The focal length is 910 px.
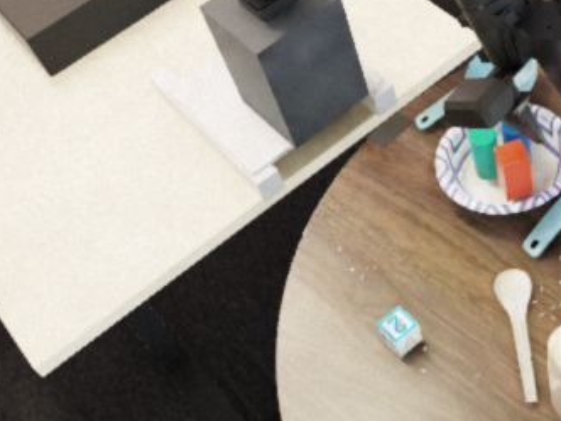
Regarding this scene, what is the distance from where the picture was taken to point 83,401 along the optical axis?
226.0cm

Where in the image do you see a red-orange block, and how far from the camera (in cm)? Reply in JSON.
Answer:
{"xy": [517, 168], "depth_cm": 90.4}

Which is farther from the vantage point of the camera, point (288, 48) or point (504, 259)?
point (288, 48)

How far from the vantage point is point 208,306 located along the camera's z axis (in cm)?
232.0

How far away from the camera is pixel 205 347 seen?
2.252 metres

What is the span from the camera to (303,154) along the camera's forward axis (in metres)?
1.400

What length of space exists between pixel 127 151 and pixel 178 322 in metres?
0.896

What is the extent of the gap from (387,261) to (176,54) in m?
0.784

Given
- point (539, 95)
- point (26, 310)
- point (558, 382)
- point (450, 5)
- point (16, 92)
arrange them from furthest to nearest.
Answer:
point (450, 5), point (16, 92), point (26, 310), point (539, 95), point (558, 382)

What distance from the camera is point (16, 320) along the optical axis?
136.6cm

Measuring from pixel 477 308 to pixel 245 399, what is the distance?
4.337 ft

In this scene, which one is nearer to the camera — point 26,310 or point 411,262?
point 411,262

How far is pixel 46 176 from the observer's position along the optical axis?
4.981 ft

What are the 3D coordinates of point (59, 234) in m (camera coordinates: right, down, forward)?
(-0.326, 0.036, 1.439)

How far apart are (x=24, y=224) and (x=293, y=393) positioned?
720 millimetres

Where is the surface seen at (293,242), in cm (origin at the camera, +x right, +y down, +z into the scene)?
(3.5, 8.3, 236.4)

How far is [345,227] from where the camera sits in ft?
3.244

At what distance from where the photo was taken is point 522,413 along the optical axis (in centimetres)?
80.9
